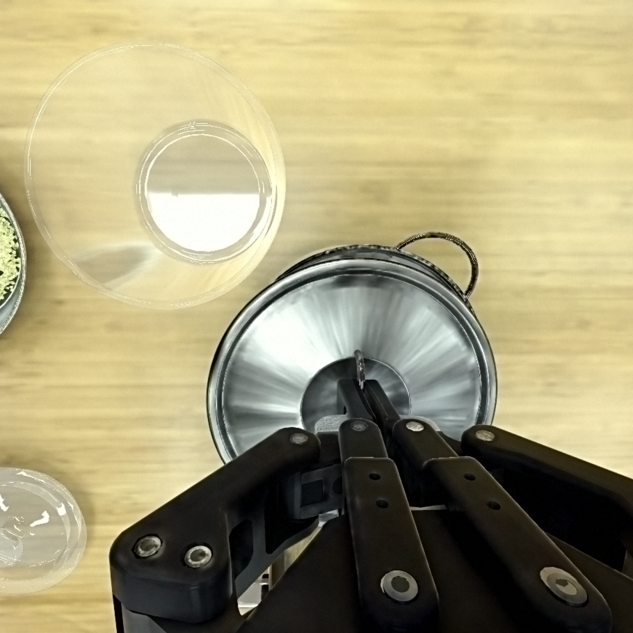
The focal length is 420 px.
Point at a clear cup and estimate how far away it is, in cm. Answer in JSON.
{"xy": [157, 172], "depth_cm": 22.7}
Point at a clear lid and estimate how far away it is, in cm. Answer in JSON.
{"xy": [35, 513], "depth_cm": 26.9}
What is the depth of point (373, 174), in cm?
23.8
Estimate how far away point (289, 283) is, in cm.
16.2
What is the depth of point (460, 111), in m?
0.233
